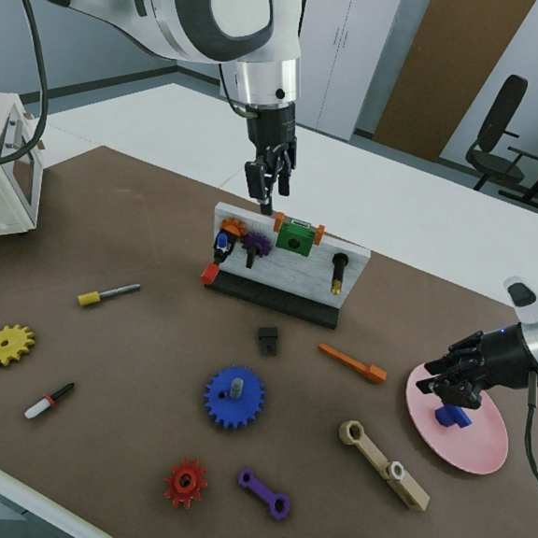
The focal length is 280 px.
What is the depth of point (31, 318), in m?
0.525
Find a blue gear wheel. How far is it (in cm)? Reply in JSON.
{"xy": [248, 398], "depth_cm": 48.1}
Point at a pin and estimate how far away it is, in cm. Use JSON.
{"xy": [67, 388], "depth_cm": 45.0}
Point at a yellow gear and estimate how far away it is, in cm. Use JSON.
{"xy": [14, 339], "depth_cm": 48.1}
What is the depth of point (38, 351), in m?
0.488
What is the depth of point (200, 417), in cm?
46.8
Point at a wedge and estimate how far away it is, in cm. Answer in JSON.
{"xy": [373, 370], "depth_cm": 56.2}
